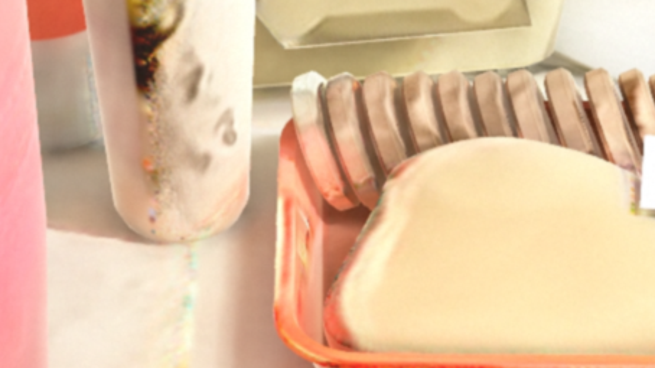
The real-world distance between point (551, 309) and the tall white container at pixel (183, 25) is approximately 17.6 cm.
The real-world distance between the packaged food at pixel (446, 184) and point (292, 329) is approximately 9.2 cm.
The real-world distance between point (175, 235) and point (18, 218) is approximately 25.4 cm.
